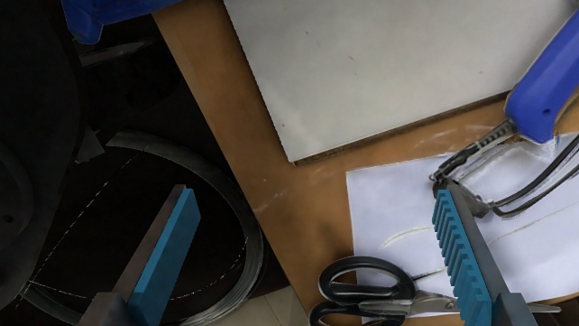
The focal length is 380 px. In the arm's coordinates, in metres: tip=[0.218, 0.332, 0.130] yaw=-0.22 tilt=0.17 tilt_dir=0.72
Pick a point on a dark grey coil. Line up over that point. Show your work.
Dark grey coil: pixel (224, 184)
Going straight down, the gripper lands at: (307, 126)
Gap right in the picture: about -0.105 m
Gap up in the picture: about -0.178 m
Picture right, in the arm's axes = (cos(yaw), sin(yaw)) = (cos(-0.22), sin(-0.22)) = (0.976, -0.218)
Picture up, in the arm's axes = (-sin(yaw), cos(yaw)) = (0.218, 0.976)
Move = gap right * picture right + gap up * picture up = -0.105 * (0.976, -0.218) + (-0.178) * (0.218, 0.976) = (-0.141, -0.151) m
Goal = tip + move = (0.218, 0.332) + (-0.141, -0.151) = (0.077, 0.181) m
Distance to move = sqrt((-0.141)^2 + (-0.151)^2) = 0.207 m
Lined up before the move (within 0.02 m)? 0.207 >= 0.02, so no
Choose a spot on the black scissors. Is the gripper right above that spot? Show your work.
Black scissors: pixel (407, 299)
Going straight down, the gripper lands at: (307, 126)
Gap right in the picture: about 0.069 m
Gap up in the picture: about -0.138 m
Picture right, in the arm's axes = (cos(yaw), sin(yaw)) = (cos(-0.22), sin(-0.22)) = (0.976, -0.218)
Picture up, in the arm's axes = (-sin(yaw), cos(yaw)) = (0.218, 0.976)
Move = gap right * picture right + gap up * picture up = 0.069 * (0.976, -0.218) + (-0.138) * (0.218, 0.976) = (0.037, -0.150) m
Goal = tip + move = (0.218, 0.332) + (0.037, -0.150) = (0.255, 0.182) m
Distance to move = sqrt(0.037^2 + (-0.150)^2) = 0.154 m
Lined up (within 0.02 m)? 0.154 >= 0.02, so no
